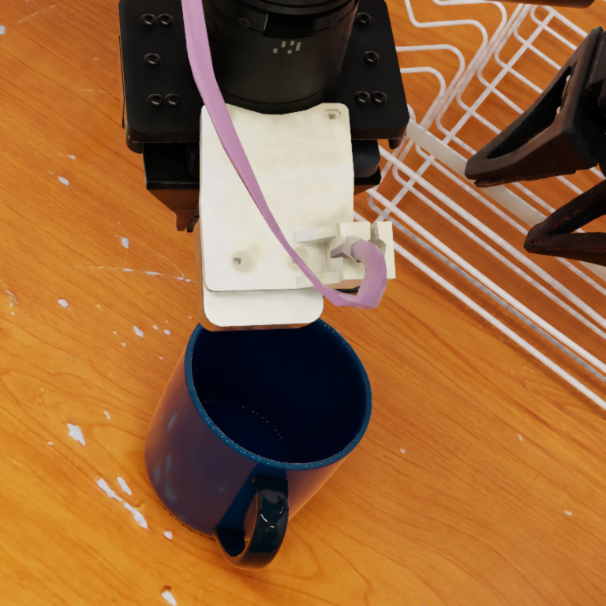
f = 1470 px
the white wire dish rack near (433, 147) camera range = 74.6 cm
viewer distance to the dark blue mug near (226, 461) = 64.2 cm
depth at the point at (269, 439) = 73.9 cm
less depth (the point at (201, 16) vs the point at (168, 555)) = the point at (201, 16)
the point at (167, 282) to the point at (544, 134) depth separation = 18.0 cm
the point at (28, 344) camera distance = 72.7 cm
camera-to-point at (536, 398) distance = 83.1 cm
